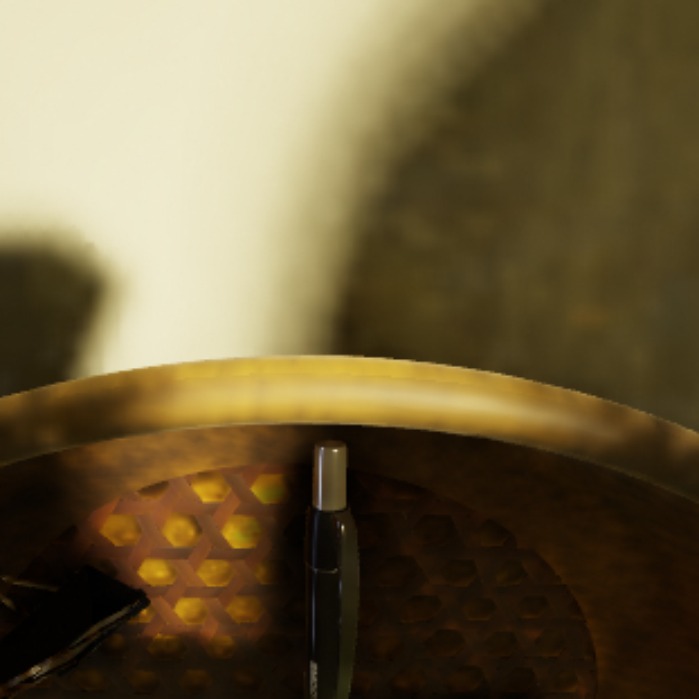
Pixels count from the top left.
<question>What is the distance between the spot at pixel [549, 106] and the black binder clip at [41, 630], measured point to point?
(1) 16.1 centimeters (2) 29.4 centimeters (3) 8.8 centimeters</question>
<answer>1</answer>
<question>What is the distance between the spot at pixel [574, 336] and the spot at pixel [340, 547], measured point to point?
(1) 55.5 centimeters (2) 7.4 centimeters (3) 28.3 centimeters (4) 14.4 centimeters</question>
<answer>2</answer>
<question>What is the distance between the spot at pixel [410, 457] and the spot at pixel [147, 43], measured point to point?
(1) 9.9 centimeters (2) 44.2 centimeters (3) 4.7 centimeters (4) 20.9 centimeters</question>
<answer>1</answer>
<question>What is the distance between the spot at pixel [614, 558] and the spot at pixel [50, 500], measured point to point?
(1) 25.1 centimeters (2) 47.6 centimeters (3) 13.3 centimeters</question>
<answer>3</answer>
<question>What's the depth to the spot at pixel [614, 558]?
(1) 21.6 centimeters (2) 5.1 centimeters (3) 2.5 centimeters (4) 10.5 centimeters</question>
<answer>4</answer>
